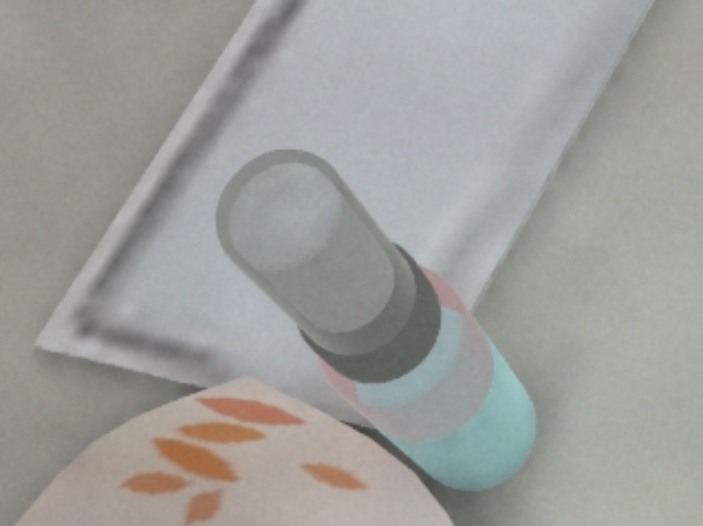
farther one between the surface at (483,227) and the small bottle seen at (419,406) ... The surface at (483,227).
measured depth of the surface at (338,478) ... 26.9 centimeters.
3D dist the surface at (102,474) to the small bottle seen at (419,406) ... 11.1 centimeters.
estimated depth of the surface at (102,474) ... 29.5 centimeters.
lens-to-surface at (225,344) distance ... 30.1 centimeters.
estimated depth of the surface at (364,91) ... 31.8 centimeters.
distance the surface at (483,227) to the surface at (338,478) ... 6.9 centimeters.
the surface at (117,463) depth from viewpoint ... 29.4 centimeters.
